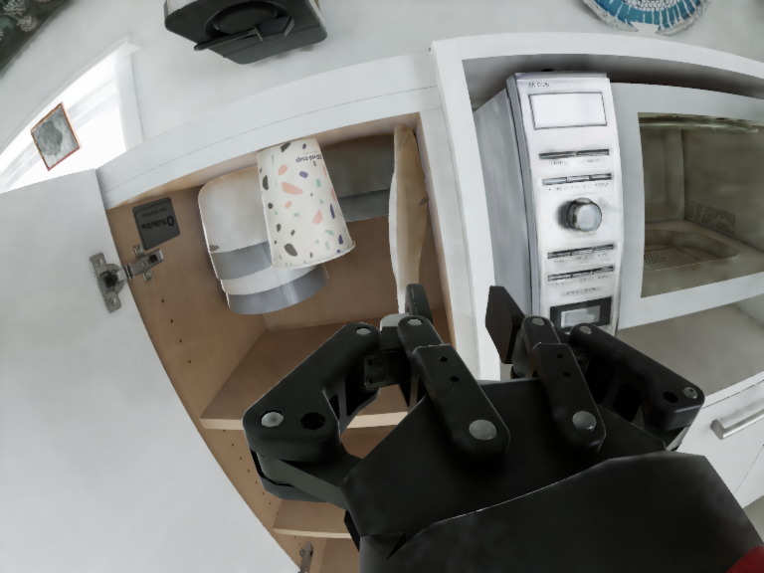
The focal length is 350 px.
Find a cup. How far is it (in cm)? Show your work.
Pixel: (304, 227)
Edges: (264, 212), (336, 195)
Span in the image = √((336 - 264)² + (212 - 195)²) = 74 px
Actual span ≈ 6.9 cm
Distance from the camera = focal length × actual span / span in the image = 350 × 6.9 / 74 = 32.6 cm
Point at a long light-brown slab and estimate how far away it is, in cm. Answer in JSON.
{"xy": [411, 244], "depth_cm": 44.2}
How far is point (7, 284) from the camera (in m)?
0.191
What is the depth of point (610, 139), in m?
0.235
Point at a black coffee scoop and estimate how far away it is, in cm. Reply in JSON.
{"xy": [273, 34], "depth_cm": 38.8}
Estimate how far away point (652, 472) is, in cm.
3.2
